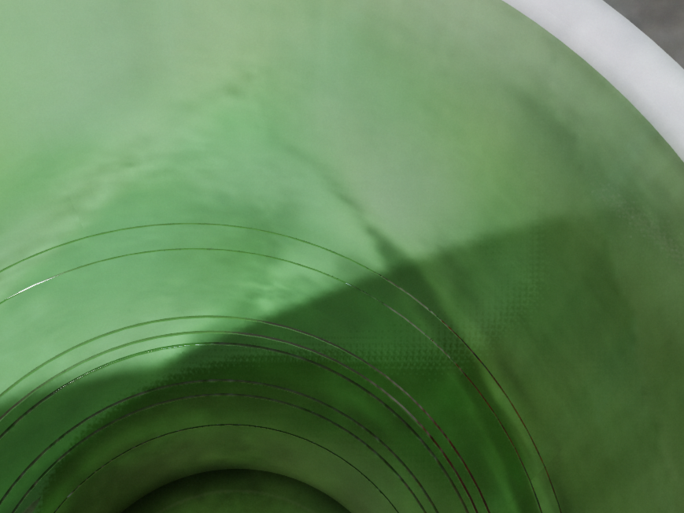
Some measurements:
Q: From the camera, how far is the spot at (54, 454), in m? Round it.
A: 0.15
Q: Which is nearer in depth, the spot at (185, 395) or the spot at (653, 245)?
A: spot at (653, 245)
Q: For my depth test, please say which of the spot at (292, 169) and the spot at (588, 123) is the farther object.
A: spot at (292, 169)
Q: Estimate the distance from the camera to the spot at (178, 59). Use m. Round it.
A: 0.08
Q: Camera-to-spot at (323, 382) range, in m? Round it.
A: 0.14
